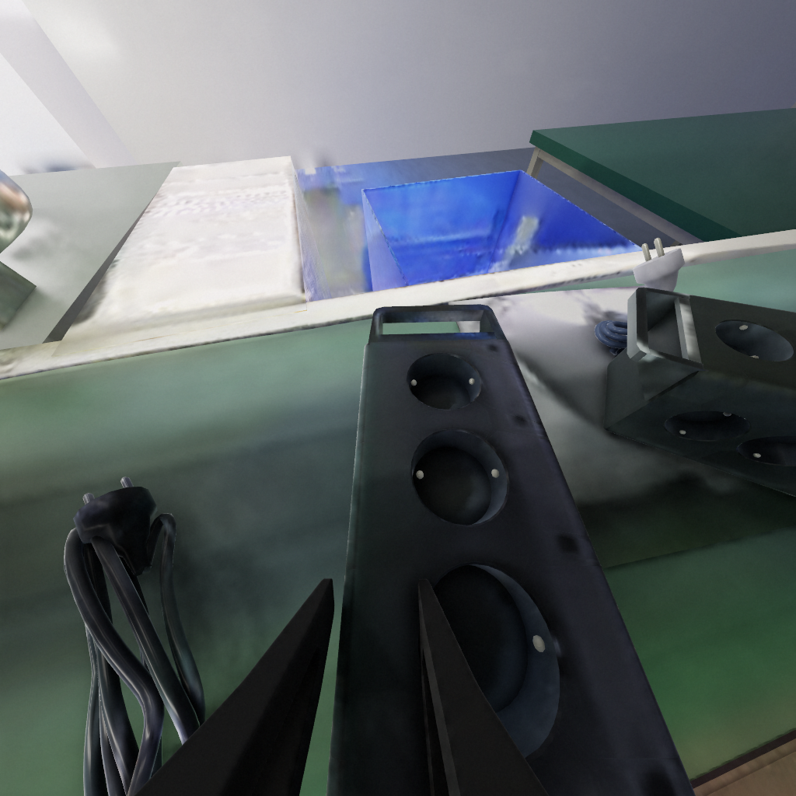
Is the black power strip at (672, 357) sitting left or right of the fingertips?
Right
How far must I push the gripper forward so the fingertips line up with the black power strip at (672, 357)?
9.8cm
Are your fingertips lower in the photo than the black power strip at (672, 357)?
Yes
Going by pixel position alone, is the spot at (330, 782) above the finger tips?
No
